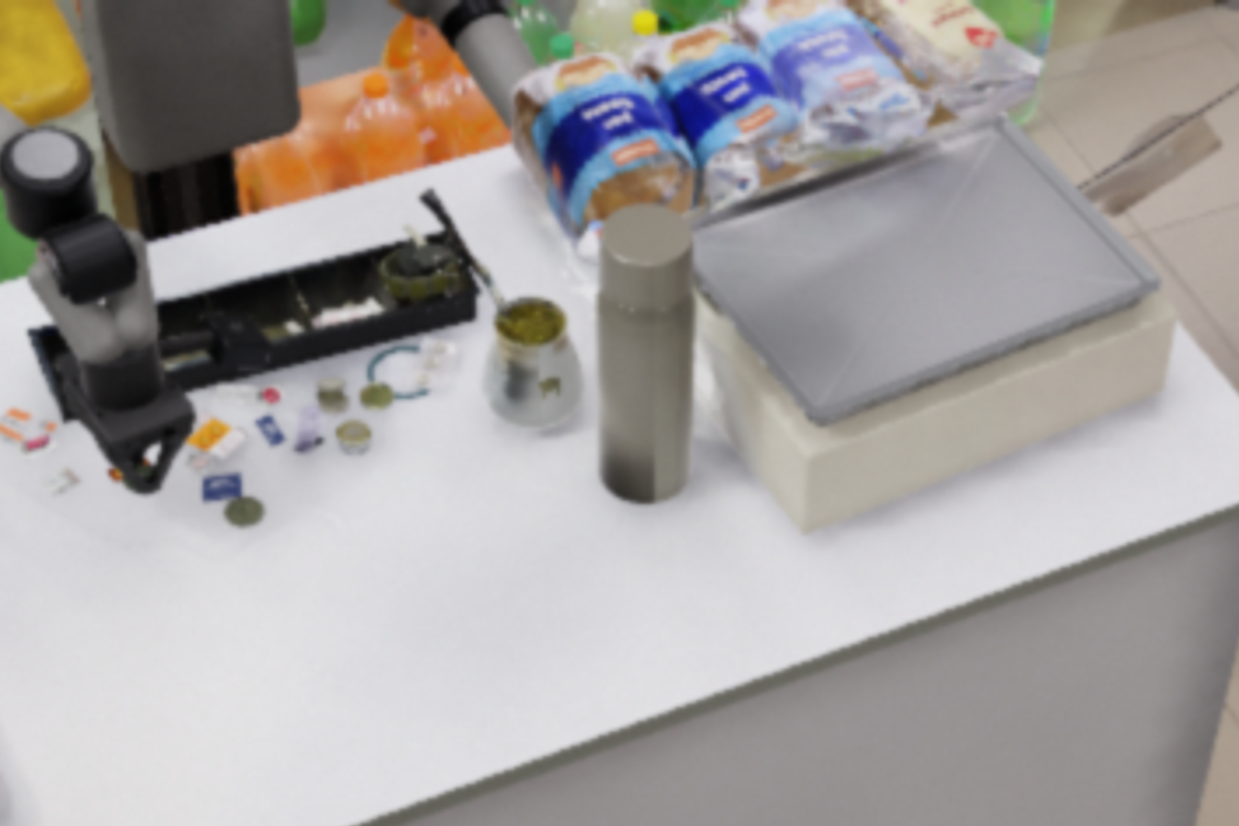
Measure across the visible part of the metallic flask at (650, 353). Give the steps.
Physical size ≈ 7.4 cm
Endpoints: (595, 353), (695, 353)
Size in pixels = 695 - 595 = 100 px
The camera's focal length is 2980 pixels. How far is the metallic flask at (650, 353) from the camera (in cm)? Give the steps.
Distance = focal length * physical size / size in pixels = 2980 * 7.4 / 100 = 220.5 cm
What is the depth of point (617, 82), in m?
2.484
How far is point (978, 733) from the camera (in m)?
2.482
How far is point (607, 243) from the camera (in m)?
2.153
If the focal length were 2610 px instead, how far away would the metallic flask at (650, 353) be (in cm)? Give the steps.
Distance = focal length * physical size / size in pixels = 2610 * 7.4 / 100 = 193.1 cm
